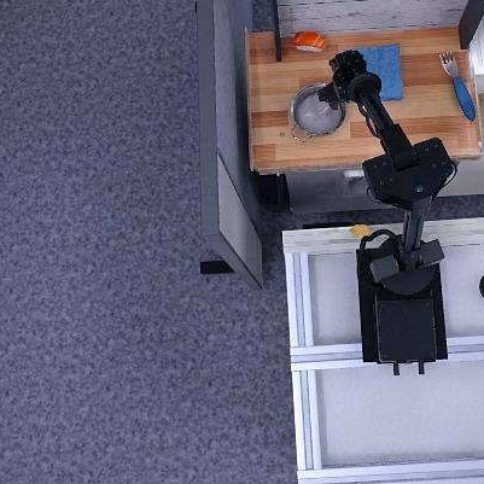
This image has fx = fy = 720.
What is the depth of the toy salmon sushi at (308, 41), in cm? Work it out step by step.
True size: about 6.1 cm
Edge pixels: (293, 41), (326, 41)
Size in pixels = 326 - 293 = 33 px
Distance from the camera = focal length * true size / size in pixels = 720 * 6.1 / 33 = 133.1 cm
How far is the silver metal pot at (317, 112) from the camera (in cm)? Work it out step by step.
True size: about 10.0 cm
Edge pixels: (290, 112), (346, 112)
Size in pixels = 346 - 290 = 56 px
Distance from the camera = focal length * true size / size in pixels = 720 * 10.0 / 56 = 128.6 cm
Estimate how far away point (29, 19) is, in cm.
195.4
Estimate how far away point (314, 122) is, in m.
1.292
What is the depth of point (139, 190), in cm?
183.0
